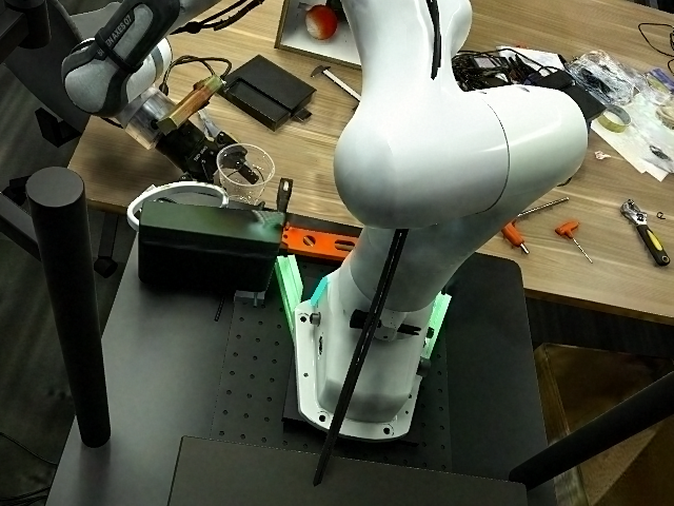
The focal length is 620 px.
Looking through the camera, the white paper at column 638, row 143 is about one hundred fifty-three centimetres away.
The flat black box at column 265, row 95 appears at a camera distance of one hundred twenty-six centimetres.
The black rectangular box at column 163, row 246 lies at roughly seventy-five centimetres from the camera.
